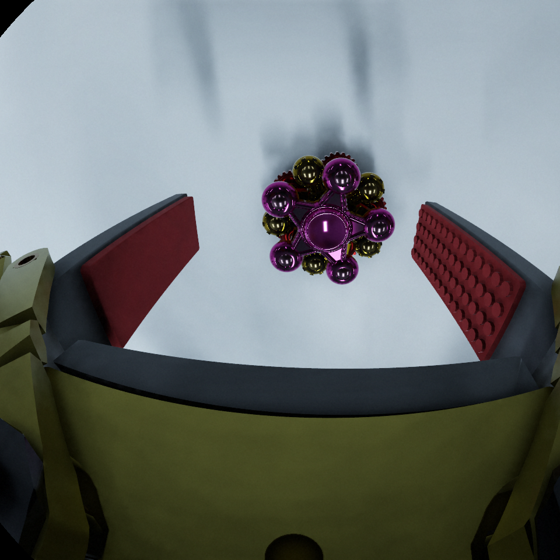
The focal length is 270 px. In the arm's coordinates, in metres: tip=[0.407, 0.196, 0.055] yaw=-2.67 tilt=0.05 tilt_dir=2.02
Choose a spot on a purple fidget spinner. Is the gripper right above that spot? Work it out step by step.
Purple fidget spinner: pixel (318, 234)
Where the gripper would land: (306, 187)
Error right in the image ≈ 0.007 m
Error up in the image ≈ -0.021 m
Image right, in the arm's axes = (cos(yaw), sin(yaw)) = (cos(-2.67), sin(-2.67)) = (-0.891, -0.454)
Image up, in the arm's axes = (-sin(yaw), cos(yaw)) = (0.454, -0.891)
Move = error right * image right + error up * image up = 0.007 * (-0.891, -0.454) + (-0.021) * (0.454, -0.891) = (-0.016, 0.016) m
Target = tip + move = (0.407, 0.196) + (-0.016, 0.016) = (0.391, 0.212) m
Length of the move = sqrt((-0.016)^2 + 0.016^2) = 0.023 m
Lined up (within 0.02 m)? 0.023 >= 0.02, so no
